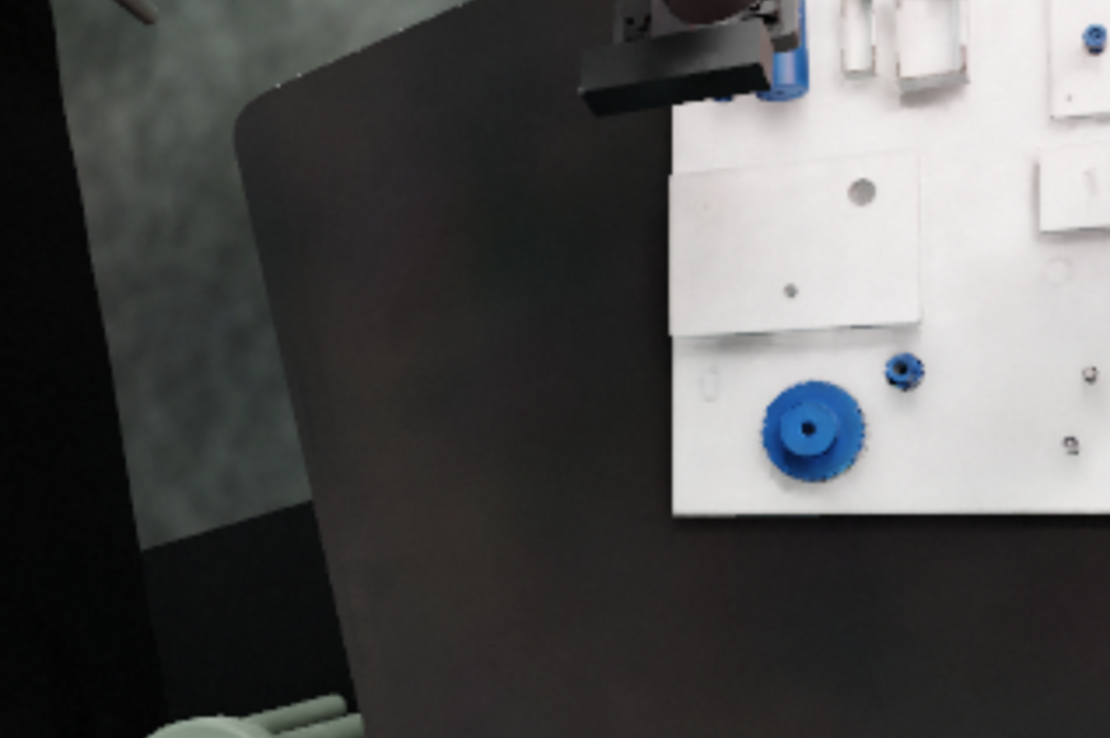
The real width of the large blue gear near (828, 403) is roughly 2.4 inches.
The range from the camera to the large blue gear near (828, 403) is 34.2 inches.
